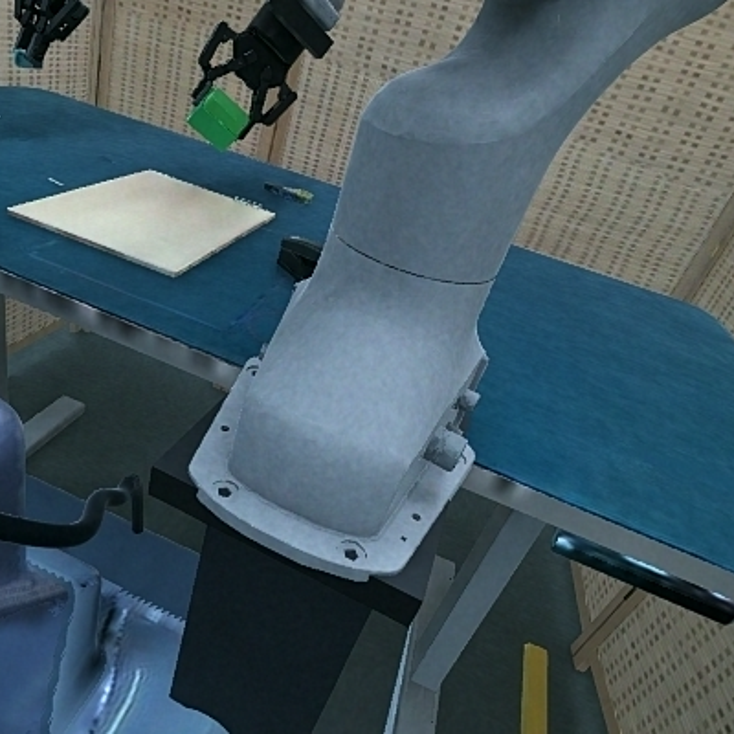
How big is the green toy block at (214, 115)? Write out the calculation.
Actual size ≈ 6.5 cm
Edges: (200, 102), (238, 137)
Apparent size = √((238 − 200)² + (137 − 102)²) = 52 px
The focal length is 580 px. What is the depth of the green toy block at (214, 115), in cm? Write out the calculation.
Distance = focal length × actual size / apparent size = 580 × 6.5 / 52 = 72.5 cm
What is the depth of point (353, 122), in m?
1.303
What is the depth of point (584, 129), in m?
1.182
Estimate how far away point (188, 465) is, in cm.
35.2
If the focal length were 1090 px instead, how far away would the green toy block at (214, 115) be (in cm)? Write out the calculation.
Distance = focal length × actual size / apparent size = 1090 × 6.5 / 52 = 136.2 cm
